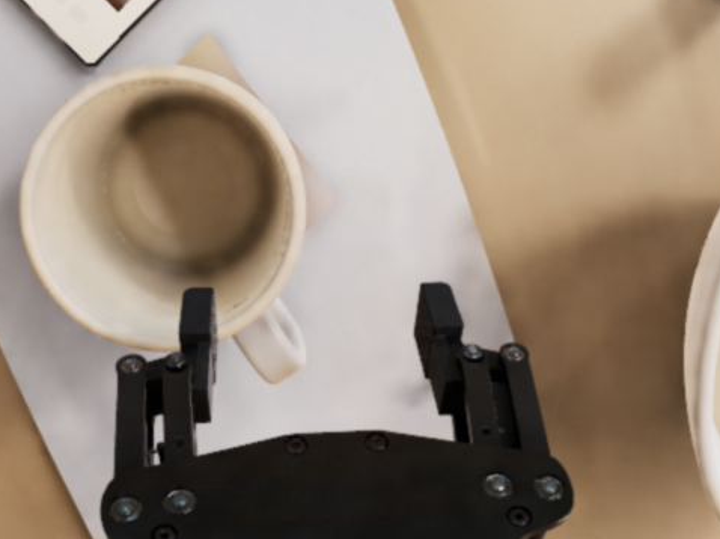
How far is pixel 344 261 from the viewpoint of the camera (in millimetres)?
295

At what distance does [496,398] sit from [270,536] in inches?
2.48

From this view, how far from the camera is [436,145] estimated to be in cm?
29.0

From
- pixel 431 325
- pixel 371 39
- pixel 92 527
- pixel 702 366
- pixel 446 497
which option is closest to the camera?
pixel 446 497

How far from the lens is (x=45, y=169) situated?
20.4 centimetres

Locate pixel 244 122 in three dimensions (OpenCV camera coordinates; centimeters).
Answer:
(-4.4, -5.6, 26.8)

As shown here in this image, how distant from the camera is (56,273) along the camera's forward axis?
207mm

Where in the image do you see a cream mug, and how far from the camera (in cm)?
(167, 187), 27.2 cm

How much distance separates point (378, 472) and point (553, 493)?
0.034 meters

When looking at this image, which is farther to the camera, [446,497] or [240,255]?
[240,255]

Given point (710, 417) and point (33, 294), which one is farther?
point (33, 294)

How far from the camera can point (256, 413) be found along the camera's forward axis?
1.000ft

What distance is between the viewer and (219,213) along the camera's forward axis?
27.7 centimetres

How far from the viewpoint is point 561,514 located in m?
0.129

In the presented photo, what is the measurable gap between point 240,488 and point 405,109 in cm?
19.1

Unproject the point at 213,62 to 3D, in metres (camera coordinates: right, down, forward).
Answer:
(-0.056, -0.080, 0.268)

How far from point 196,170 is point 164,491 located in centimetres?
16.7

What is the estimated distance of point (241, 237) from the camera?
0.280 meters
